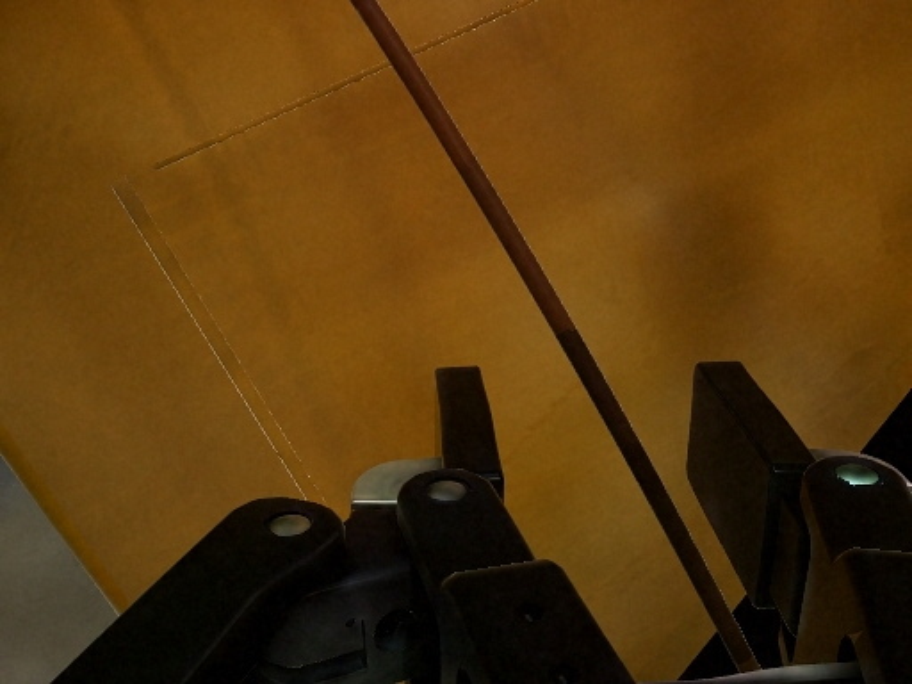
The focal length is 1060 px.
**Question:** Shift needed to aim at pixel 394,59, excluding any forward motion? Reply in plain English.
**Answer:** Go 3 cm to the left and 5 cm up.

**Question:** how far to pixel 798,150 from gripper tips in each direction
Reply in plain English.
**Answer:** Estimate: 10 cm to the right, 0 cm up and 19 cm forward.

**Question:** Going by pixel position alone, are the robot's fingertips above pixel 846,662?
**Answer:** Yes.

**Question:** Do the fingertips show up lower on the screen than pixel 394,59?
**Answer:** Yes.

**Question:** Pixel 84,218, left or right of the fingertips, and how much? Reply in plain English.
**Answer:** It comes to 12 cm to the left.

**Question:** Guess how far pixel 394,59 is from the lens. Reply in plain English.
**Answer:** About 19 cm from the camera.

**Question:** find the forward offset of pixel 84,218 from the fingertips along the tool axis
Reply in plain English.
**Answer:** It's 13 cm.

